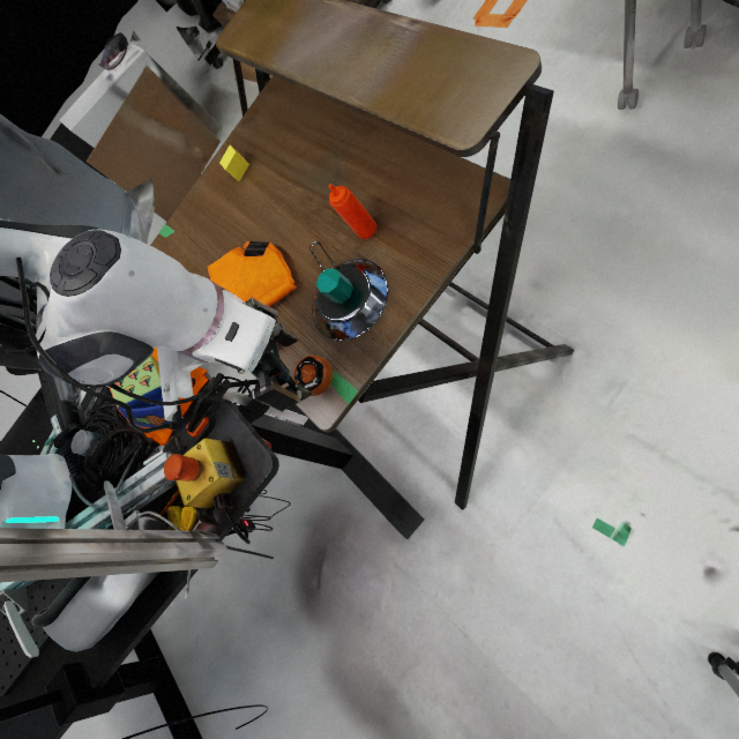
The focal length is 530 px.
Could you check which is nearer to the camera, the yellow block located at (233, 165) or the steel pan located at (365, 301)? The steel pan is closer.
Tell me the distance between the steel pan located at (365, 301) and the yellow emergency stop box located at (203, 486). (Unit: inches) It's about 14.1 inches.
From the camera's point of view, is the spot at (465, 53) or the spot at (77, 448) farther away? The spot at (77, 448), by depth.
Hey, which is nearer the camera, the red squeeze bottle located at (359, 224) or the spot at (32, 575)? Going with the spot at (32, 575).
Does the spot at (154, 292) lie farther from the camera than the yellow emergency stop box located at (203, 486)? No
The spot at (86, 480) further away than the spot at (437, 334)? No
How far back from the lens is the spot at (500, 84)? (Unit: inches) Roughly 25.2 inches from the viewpoint.
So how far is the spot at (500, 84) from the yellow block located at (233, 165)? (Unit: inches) 21.7 inches or so.
